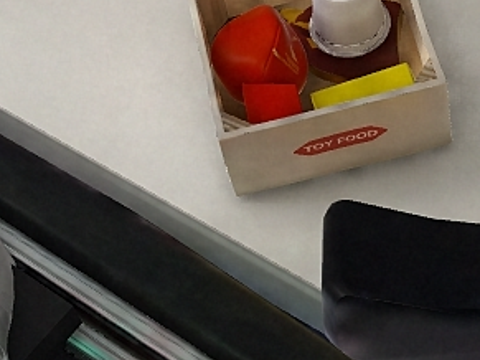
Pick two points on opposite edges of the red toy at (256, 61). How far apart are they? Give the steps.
Actual size ≈ 5.5 cm
Edges: (221, 82), (298, 37)
Apparent size = √((298 - 221)² + (82 - 37)²) = 89 px
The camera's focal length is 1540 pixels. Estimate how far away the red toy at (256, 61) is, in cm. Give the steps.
Depth = focal length × actual size / apparent size = 1540 × 5.5 / 89 = 95.2 cm
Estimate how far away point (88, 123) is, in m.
0.932
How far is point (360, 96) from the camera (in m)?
0.893
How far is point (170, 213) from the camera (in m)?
0.907
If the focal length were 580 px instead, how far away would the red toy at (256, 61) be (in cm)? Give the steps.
Depth = focal length × actual size / apparent size = 580 × 5.5 / 89 = 35.8 cm
